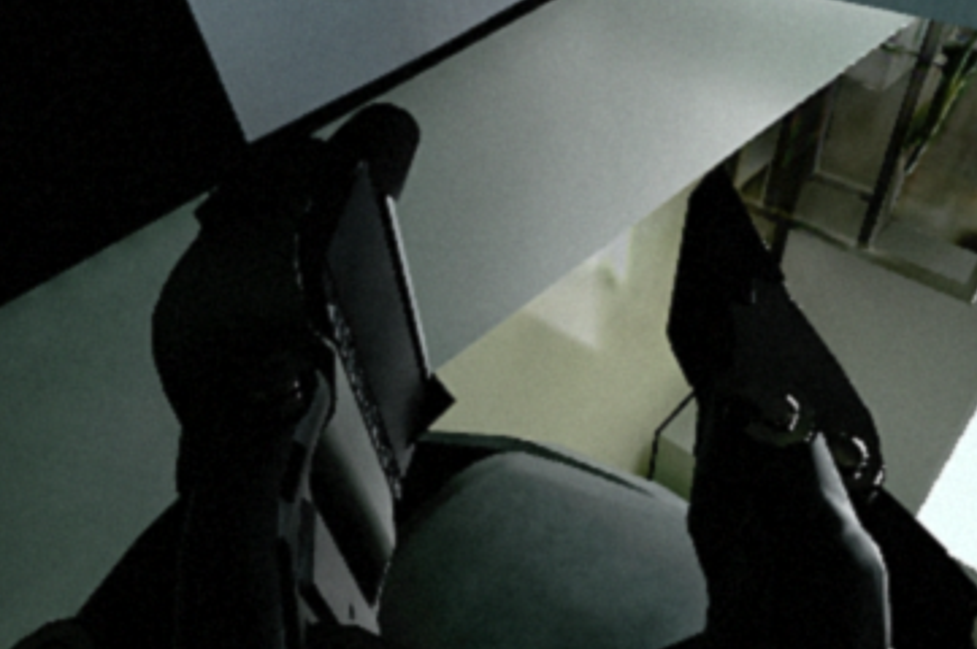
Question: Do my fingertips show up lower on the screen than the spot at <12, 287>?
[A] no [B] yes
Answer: [A]

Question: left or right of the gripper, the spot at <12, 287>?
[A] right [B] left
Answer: [B]

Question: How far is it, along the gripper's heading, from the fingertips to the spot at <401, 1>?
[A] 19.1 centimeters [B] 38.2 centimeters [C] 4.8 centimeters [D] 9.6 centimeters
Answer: [D]

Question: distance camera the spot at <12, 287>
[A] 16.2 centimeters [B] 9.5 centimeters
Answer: [A]

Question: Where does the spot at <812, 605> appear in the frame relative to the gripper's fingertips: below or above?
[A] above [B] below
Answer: [B]

